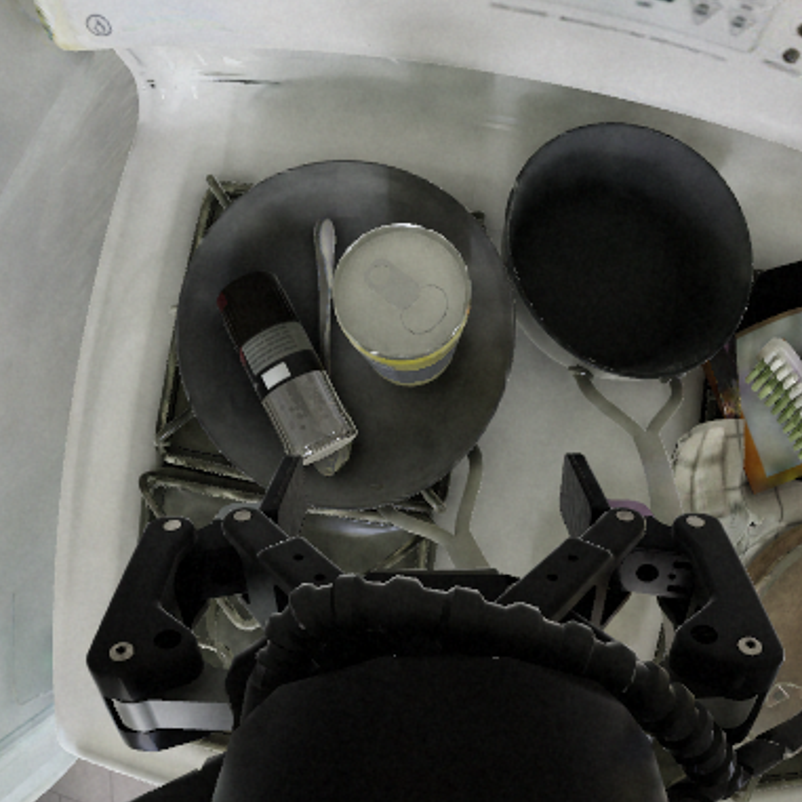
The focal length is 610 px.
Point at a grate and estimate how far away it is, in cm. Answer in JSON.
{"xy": [182, 417], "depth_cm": 38.1}
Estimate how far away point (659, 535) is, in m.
0.15
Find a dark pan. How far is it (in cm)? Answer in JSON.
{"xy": [659, 262], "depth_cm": 42.6}
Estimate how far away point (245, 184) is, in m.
0.43
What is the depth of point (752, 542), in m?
0.36
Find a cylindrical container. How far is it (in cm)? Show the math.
Location: (304, 394)
Endpoints: (245, 294), (327, 454)
Apparent size = sqrt((327 - 245)^2 + (454 - 294)^2) = 180 px
True size: about 10.5 cm
Depth = focal length * true size / apparent size = 610 * 10.5 / 180 = 35.6 cm
